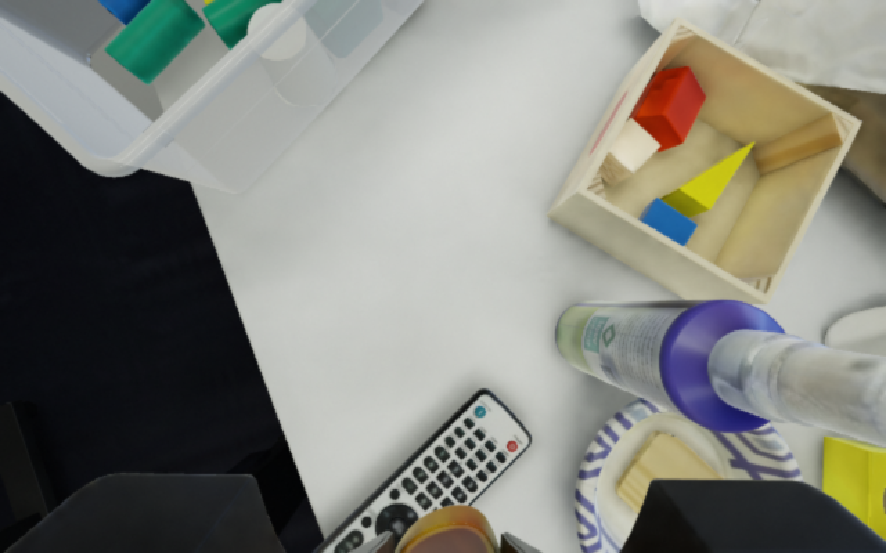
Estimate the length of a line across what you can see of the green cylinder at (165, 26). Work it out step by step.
True size: about 6.1 cm
Edges: (126, 67), (187, 4)
Apparent size = sqrt((187 - 126)^2 + (67 - 4)^2) = 88 px
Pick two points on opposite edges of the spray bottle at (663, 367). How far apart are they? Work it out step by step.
True size: about 4.7 cm
Edges: (658, 406), (674, 300)
Apparent size = sqrt((674 - 658)^2 + (406 - 300)^2) = 107 px
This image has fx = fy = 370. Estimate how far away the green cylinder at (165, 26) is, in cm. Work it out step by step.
Depth = focal length * true size / apparent size = 370 * 6.1 / 88 = 25.6 cm
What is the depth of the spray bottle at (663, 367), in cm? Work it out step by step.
Depth = focal length * true size / apparent size = 370 * 4.7 / 107 = 16.3 cm
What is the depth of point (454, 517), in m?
0.13
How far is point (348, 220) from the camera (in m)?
0.28
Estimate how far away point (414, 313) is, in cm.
27.4
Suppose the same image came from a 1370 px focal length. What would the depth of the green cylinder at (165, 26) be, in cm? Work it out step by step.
Depth = focal length * true size / apparent size = 1370 * 6.1 / 88 = 95.0 cm
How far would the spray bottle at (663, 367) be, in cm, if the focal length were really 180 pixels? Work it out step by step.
Depth = focal length * true size / apparent size = 180 * 4.7 / 107 = 7.9 cm
